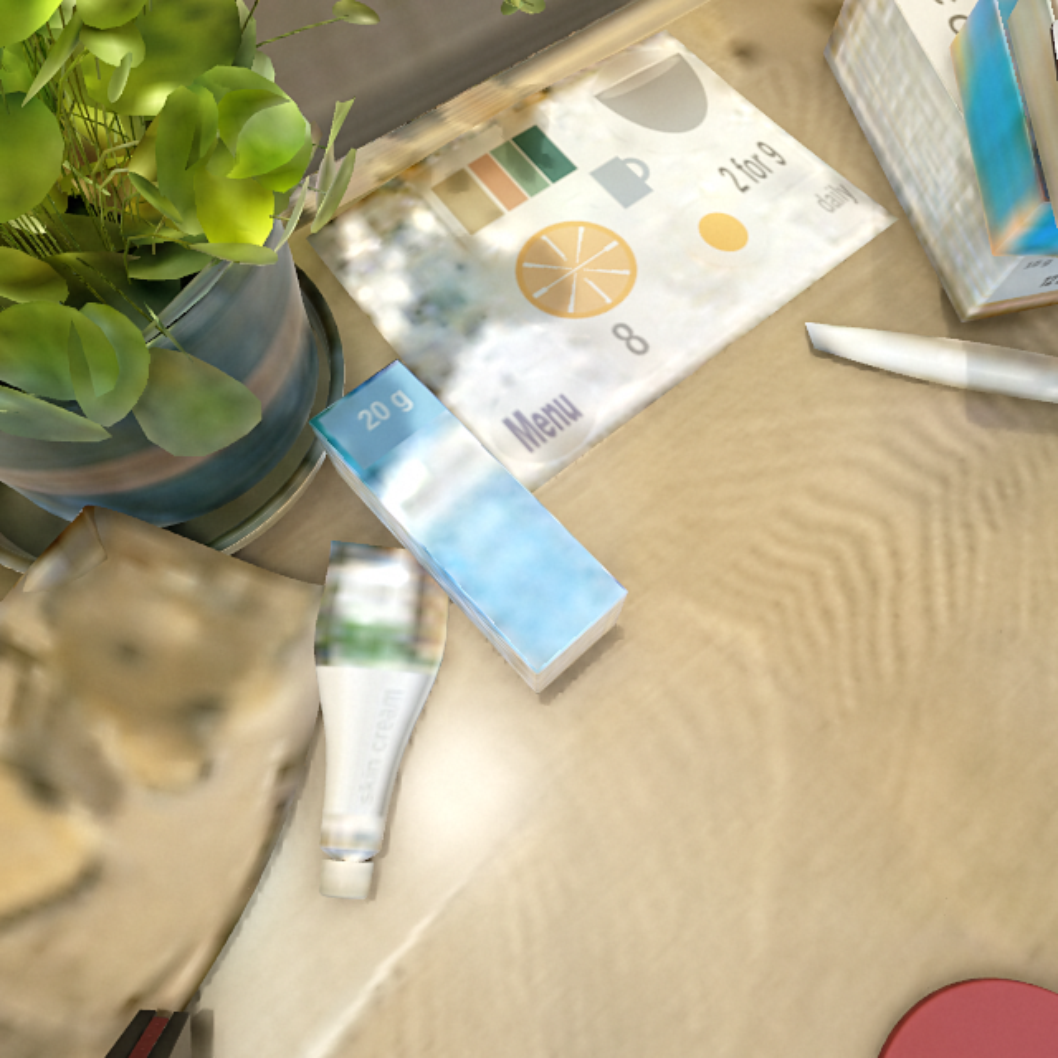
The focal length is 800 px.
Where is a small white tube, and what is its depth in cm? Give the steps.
Pixel: (397, 617)
Edge pixels: (348, 861), (393, 547)
Size in pixels = √((393 − 348)² + (861 − 547)²) = 317 px
Actual size ≈ 10.4 cm
Depth = focal length × actual size / size in pixels = 800 × 10.4 / 317 = 26.2 cm
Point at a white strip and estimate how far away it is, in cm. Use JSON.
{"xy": [901, 349], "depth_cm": 32.2}
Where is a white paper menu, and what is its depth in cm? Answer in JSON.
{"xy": [539, 324], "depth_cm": 32.8}
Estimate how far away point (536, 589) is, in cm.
24.4
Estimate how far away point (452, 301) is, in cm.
33.1
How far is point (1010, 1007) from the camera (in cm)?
23.7
